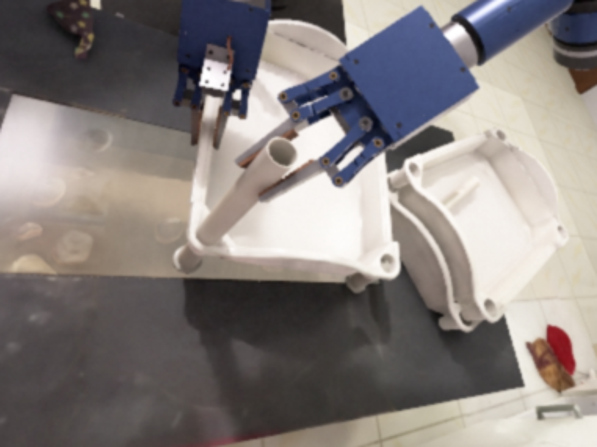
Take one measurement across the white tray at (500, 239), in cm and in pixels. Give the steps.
Physical size: about 28.7 cm
Opposite edges: (449, 144), (527, 283)
Size in pixels = sqrt((527 - 449)^2 + (283 - 144)^2) = 159 px
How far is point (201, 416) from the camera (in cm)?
43.4
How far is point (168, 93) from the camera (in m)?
0.589
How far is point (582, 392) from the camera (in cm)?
130.5
